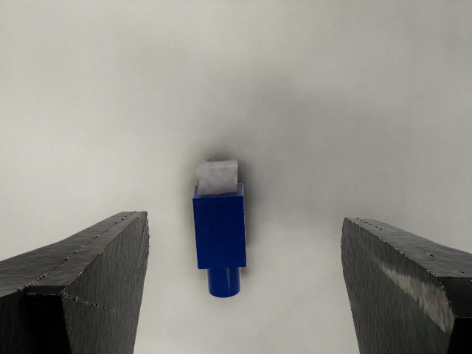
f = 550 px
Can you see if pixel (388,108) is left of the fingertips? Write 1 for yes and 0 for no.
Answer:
0
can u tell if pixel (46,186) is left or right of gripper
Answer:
Left.
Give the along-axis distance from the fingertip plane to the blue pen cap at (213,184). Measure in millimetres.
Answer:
About 25 mm.
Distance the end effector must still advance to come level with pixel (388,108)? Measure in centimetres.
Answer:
About 4.3 cm.
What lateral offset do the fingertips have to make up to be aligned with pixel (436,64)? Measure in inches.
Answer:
Right 2.1 in.
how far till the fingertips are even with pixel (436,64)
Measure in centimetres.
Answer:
About 4.8 cm.
